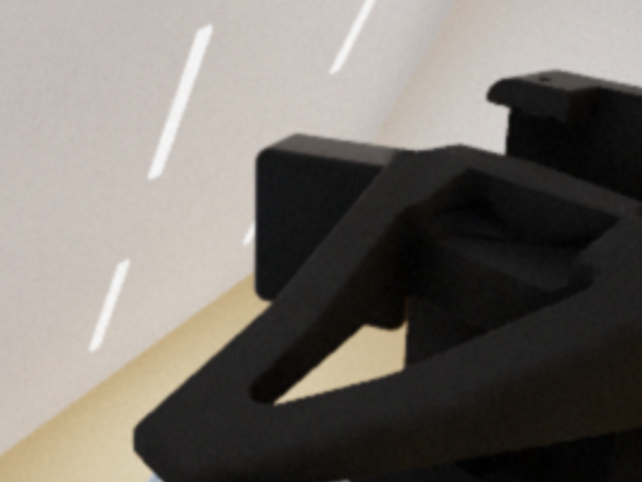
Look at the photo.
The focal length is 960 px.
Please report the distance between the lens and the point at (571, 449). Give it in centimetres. 19.2
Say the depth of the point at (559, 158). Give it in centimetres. 18.0
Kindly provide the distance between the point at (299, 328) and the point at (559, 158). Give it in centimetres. 6.9
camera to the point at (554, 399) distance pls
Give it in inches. 4.8
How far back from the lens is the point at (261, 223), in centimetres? 24.2
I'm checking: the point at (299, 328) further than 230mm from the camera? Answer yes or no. No.
